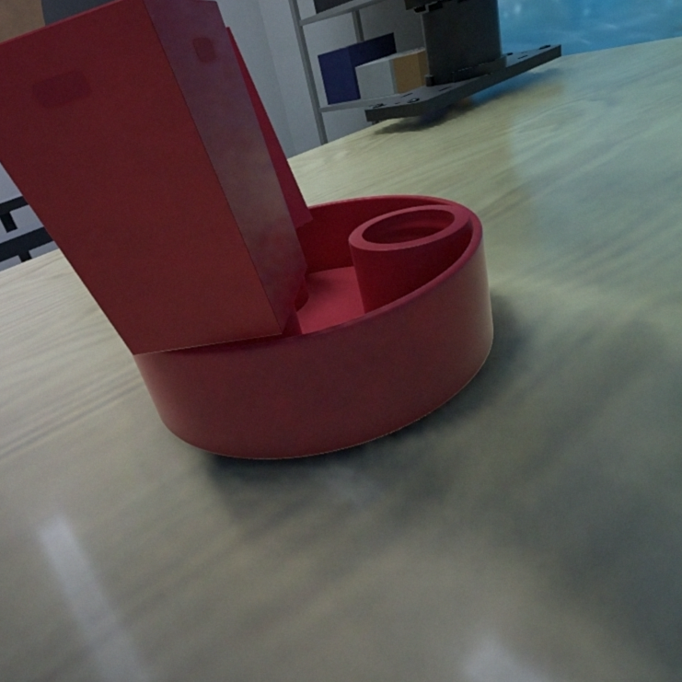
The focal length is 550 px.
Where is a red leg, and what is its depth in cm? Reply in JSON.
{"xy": [168, 137], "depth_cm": 8.4}
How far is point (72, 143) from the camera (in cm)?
8.6
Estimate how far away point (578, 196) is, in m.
0.217
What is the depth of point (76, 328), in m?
0.238
